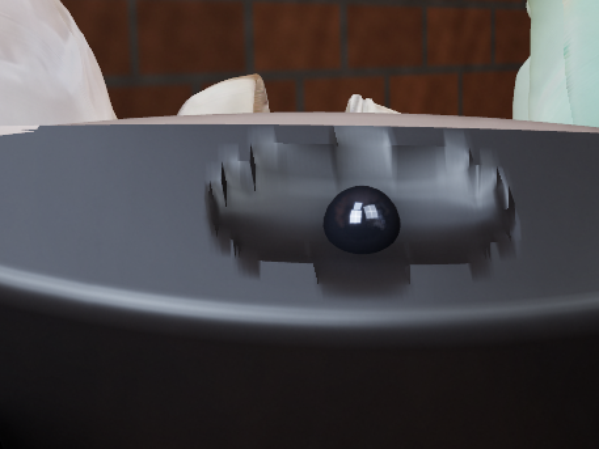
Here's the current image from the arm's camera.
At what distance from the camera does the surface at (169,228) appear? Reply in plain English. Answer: I'd estimate 0.074 m.
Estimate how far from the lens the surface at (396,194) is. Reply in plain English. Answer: It's roughly 0.076 m from the lens.
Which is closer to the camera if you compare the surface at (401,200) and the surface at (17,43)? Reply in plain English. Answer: The surface at (401,200) is closest.
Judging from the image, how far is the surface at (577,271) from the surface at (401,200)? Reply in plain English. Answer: Looks like 0.011 m.
